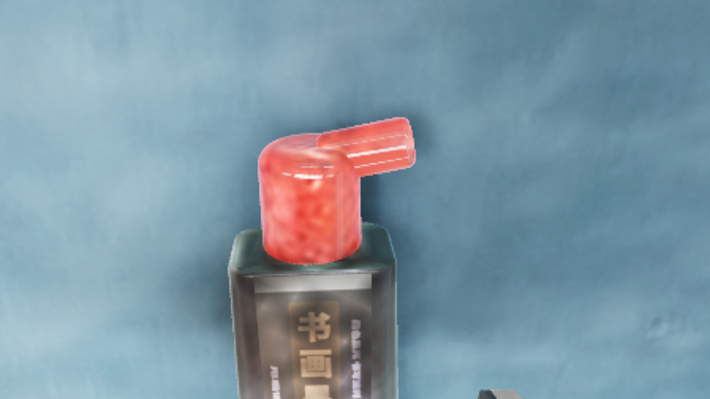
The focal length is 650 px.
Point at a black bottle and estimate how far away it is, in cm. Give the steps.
Location: (332, 374)
Opposite edges: (235, 351), (396, 344)
Size in pixels = sqrt((396 - 235)^2 + (351 - 344)^2) = 161 px
Physical size ≈ 4.4 cm
Distance from the camera = focal length * physical size / size in pixels = 650 * 4.4 / 161 = 17.8 cm
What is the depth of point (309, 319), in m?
0.17
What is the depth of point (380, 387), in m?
0.18
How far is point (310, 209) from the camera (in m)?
0.16
